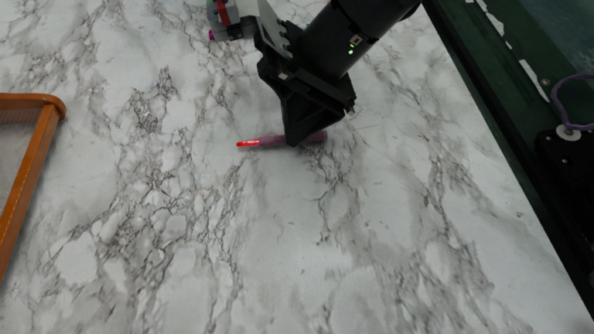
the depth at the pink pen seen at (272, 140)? 54.5 cm
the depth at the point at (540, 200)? 51.6 cm
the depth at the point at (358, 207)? 49.7 cm
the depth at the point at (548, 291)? 43.4 cm
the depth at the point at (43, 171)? 54.1 cm
